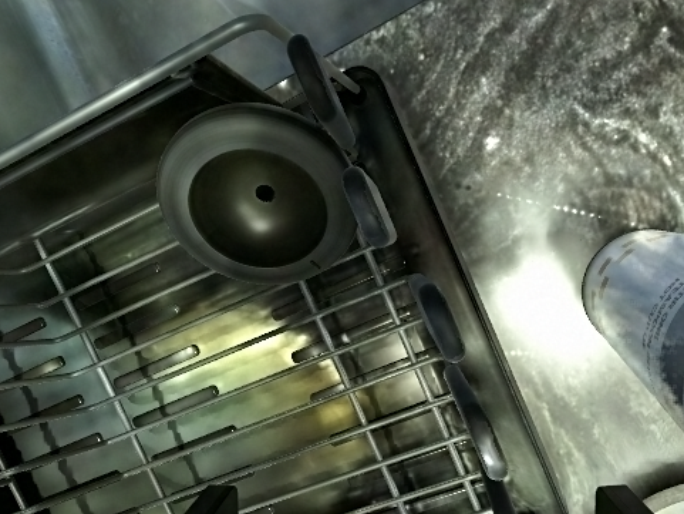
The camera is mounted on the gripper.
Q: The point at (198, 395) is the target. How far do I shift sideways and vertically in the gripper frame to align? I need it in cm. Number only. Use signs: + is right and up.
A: (-14.4, -2.9)
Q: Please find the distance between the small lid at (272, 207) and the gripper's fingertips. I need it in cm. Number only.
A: 15.9
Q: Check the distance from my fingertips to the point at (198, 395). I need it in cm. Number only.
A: 26.0
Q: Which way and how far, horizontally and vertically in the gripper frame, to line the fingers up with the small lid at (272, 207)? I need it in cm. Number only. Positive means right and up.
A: (-6.6, 8.9)
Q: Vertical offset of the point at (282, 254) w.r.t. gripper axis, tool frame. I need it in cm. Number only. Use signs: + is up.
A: 6.7
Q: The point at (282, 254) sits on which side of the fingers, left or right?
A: left
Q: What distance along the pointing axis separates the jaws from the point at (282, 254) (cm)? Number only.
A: 11.5
